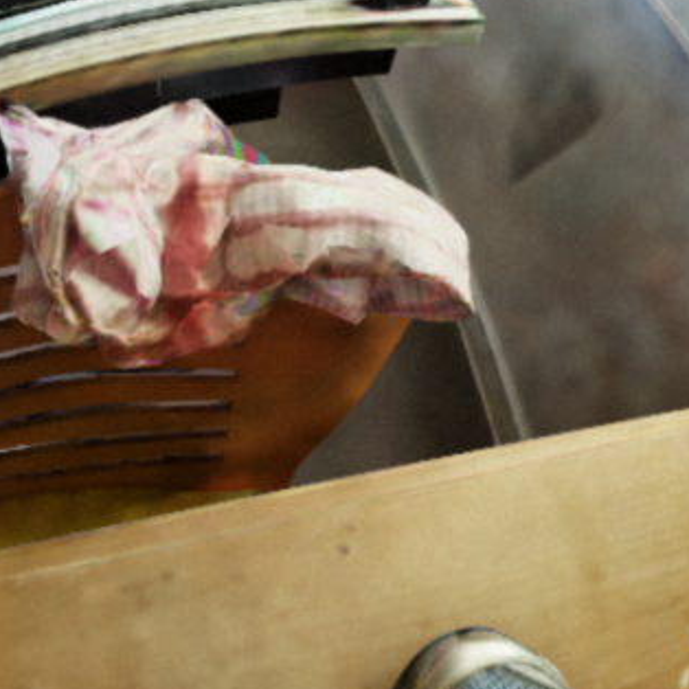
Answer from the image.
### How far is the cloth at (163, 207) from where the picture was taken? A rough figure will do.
12 in

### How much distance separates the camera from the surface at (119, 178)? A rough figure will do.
10 in

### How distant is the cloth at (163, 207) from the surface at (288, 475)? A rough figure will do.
14 in

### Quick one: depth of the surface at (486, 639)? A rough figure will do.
10 in

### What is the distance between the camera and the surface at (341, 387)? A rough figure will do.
19 in

